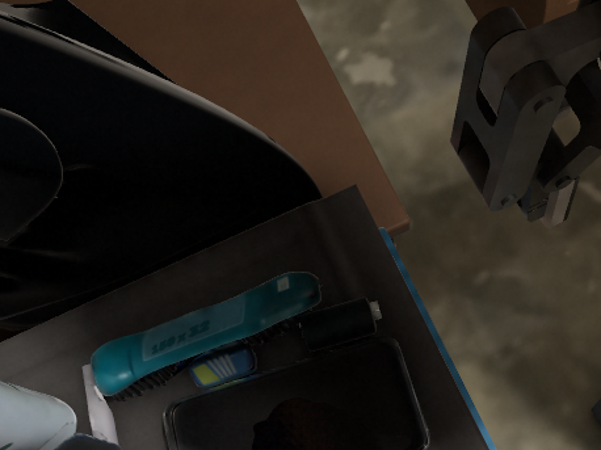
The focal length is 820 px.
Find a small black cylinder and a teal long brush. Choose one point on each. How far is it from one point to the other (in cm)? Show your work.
Small black cylinder: pixel (336, 328), depth ≈ 56.4 cm
Teal long brush: pixel (133, 366), depth ≈ 55.5 cm
Offset across the image ≈ 13.9 cm
Depth offset = 56.4 − 55.5 = 0.9 cm
Distance = √(offset across the image² + depth offset²) = √(13.9² + 0.9²) = 13.9 cm
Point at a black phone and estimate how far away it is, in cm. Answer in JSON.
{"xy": [249, 421], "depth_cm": 56.5}
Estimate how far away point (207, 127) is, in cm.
57.3
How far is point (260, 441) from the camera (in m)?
0.560
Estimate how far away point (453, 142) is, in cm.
23.9
